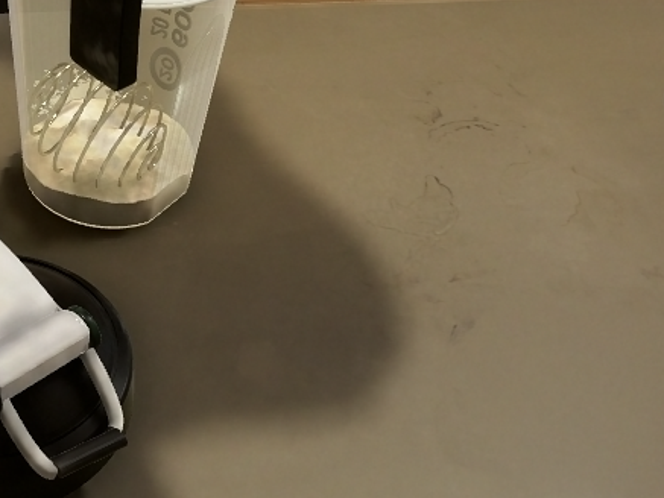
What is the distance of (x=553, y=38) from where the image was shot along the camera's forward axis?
1.905 feet

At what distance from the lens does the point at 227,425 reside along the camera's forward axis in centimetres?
34.0

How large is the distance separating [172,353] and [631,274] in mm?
214

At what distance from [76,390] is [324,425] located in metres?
0.092

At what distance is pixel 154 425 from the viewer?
1.094 ft

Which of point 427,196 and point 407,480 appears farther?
point 427,196

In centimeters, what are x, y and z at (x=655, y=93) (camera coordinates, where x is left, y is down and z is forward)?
(-18.2, -8.8, 56.1)

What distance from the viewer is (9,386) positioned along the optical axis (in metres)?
0.281

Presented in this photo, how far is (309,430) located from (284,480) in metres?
0.023

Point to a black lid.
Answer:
[32, 374]

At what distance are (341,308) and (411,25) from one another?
0.749 ft

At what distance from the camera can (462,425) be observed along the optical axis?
36.4 cm

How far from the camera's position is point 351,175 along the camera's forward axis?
1.482 feet

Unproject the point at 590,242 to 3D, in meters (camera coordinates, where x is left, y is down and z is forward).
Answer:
(-0.118, -0.003, 0.456)

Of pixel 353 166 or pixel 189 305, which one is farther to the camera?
pixel 353 166

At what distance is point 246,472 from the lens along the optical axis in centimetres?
32.9

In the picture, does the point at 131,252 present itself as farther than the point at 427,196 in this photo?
No

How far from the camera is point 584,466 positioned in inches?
14.33
